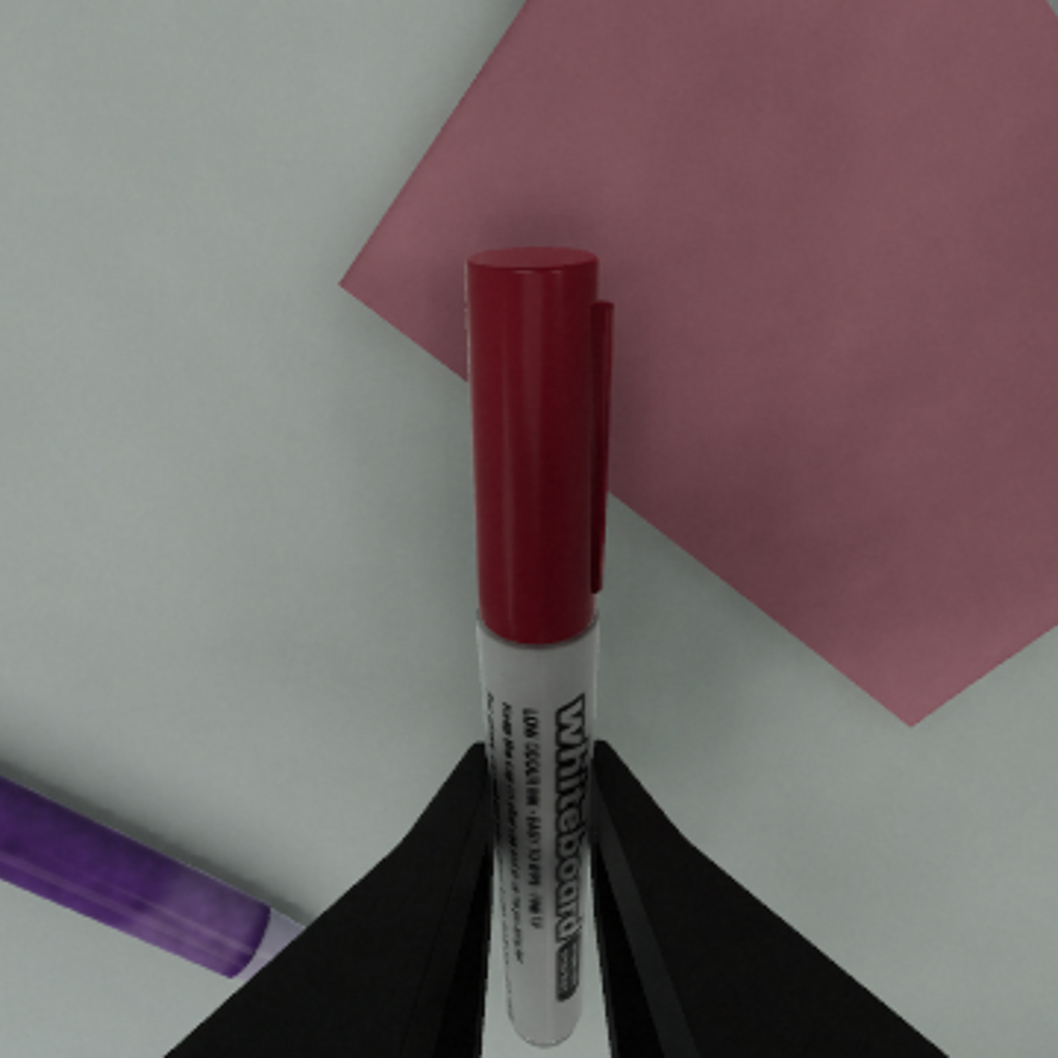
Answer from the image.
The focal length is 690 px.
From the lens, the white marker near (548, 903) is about 11.1cm away.
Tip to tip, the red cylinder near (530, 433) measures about 4.5cm.
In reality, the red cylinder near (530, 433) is 1.5cm wide.
